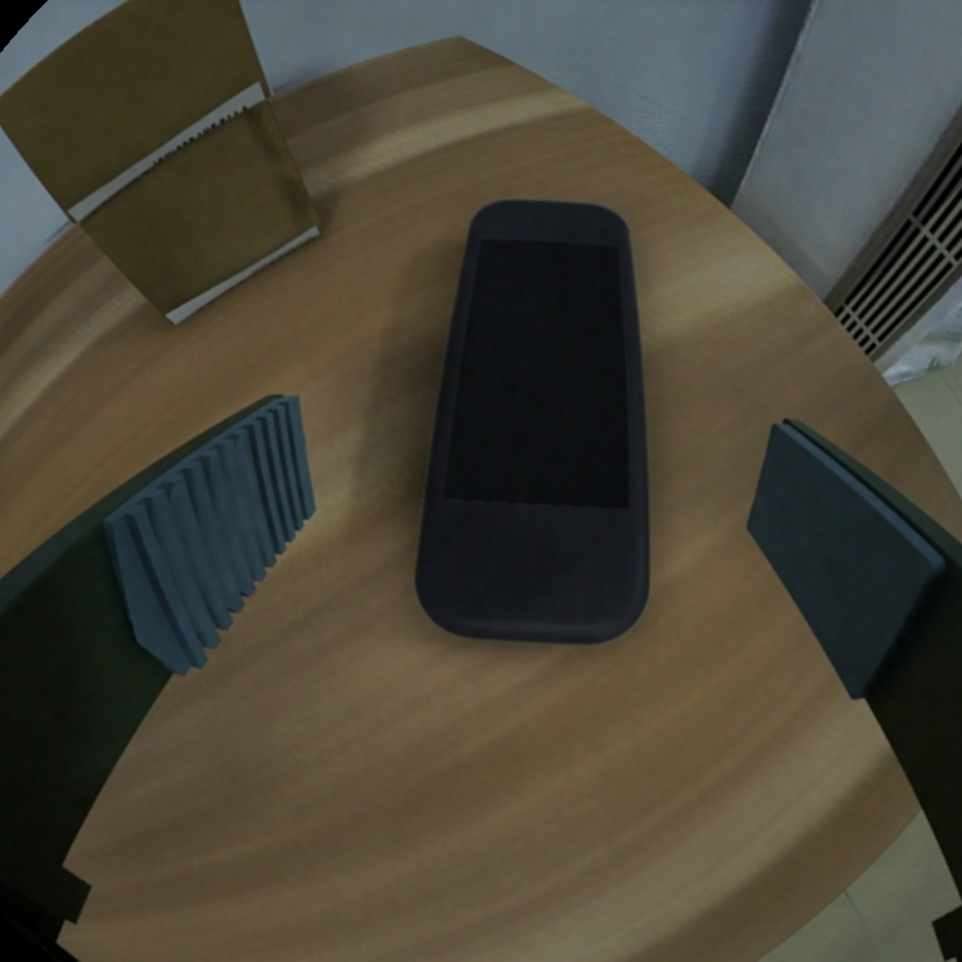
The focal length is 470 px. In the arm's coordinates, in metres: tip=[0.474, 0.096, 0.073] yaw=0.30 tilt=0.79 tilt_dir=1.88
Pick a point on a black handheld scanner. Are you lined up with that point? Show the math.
Black handheld scanner: at (509, 479)
Spot straight below the gripper: (528, 518)
Error right in the image: about -0.005 m
Error up in the image: about 0.010 m
Image right, in the arm's axes = (cos(yaw), sin(yaw)) = (cos(0.30), sin(0.30)) = (0.955, 0.296)
Image up, in the arm's axes = (-sin(yaw), cos(yaw)) = (-0.296, 0.955)
Move = error right * image right + error up * image up = -0.005 * (0.955, 0.296) + 0.010 * (-0.296, 0.955) = (-0.008, 0.008) m
New position = tip + move = (0.474, 0.096) + (-0.008, 0.008) = (0.466, 0.104) m
Length of the move = sqrt((-0.008)^2 + 0.008^2) = 0.011 m
Lined up (within 0.02 m)? 0.011 < 0.02, so yes
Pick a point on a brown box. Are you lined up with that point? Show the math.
Brown box: at (213, 64)
Spot straight below the gripper: (528, 518)
Error right in the image: about -0.115 m
Error up in the image: about 0.129 m
Image right, in the arm's axes = (cos(yaw), sin(yaw)) = (cos(0.30), sin(0.30)) = (0.955, 0.296)
Image up, in the arm's axes = (-sin(yaw), cos(yaw)) = (-0.296, 0.955)
Move = error right * image right + error up * image up = -0.115 * (0.955, 0.296) + 0.129 * (-0.296, 0.955) = (-0.148, 0.089) m
New position = tip + move = (0.474, 0.096) + (-0.148, 0.089) = (0.326, 0.185) m
Length of the move = sqrt((-0.148)^2 + 0.089^2) = 0.173 m
Lined up (within 0.02 m)? 0.173 >= 0.02, so no
